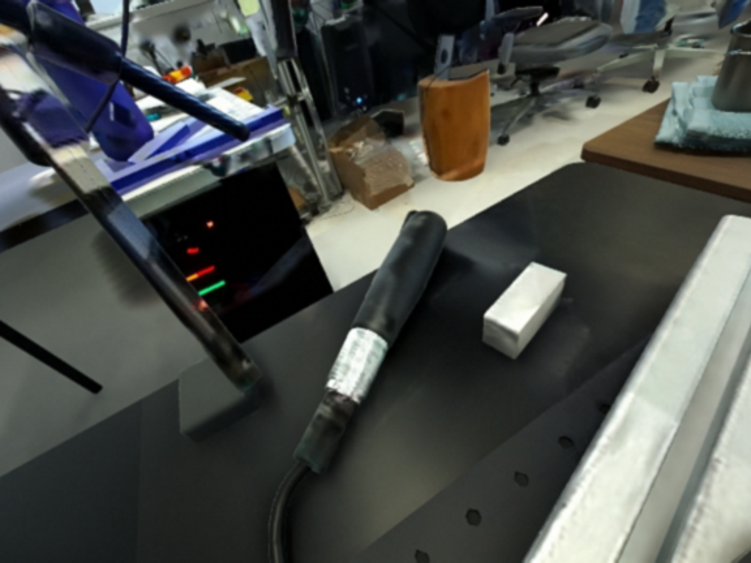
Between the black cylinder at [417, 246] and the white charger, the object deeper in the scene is the black cylinder.
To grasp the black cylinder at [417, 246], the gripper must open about 0.024 m.
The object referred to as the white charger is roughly 0.057 m long.
